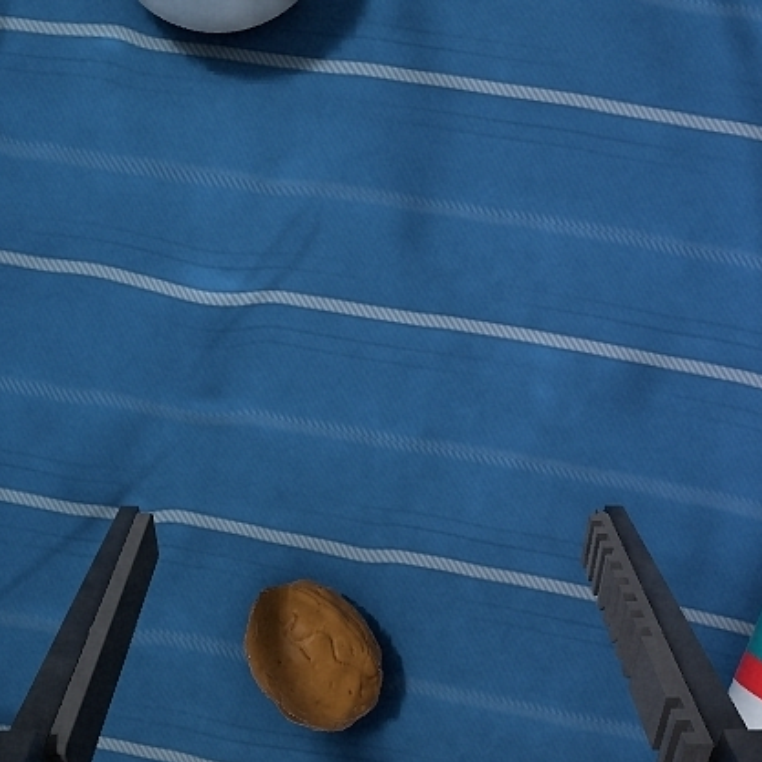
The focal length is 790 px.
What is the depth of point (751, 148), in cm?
22.3
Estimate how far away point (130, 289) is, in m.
0.23
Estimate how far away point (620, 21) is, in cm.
22.4
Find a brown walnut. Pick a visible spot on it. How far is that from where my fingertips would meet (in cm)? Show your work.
Where the fingertips would meet: at (371, 533), depth ≈ 15.9 cm
Brown walnut: at (296, 618), depth ≈ 20.2 cm
Forward = object depth - fingertip depth = 20.2 - 15.9 = 4.3 cm
Right of the fingertips ≈ -1.8 cm
Down from the fingertips ≈ 2.9 cm
Total distance = sqrt(forward^2 + right^2 + down^2) = sqrt(4.3^2 + (-1.8)^2 + 2.9^2) = 5.5 cm
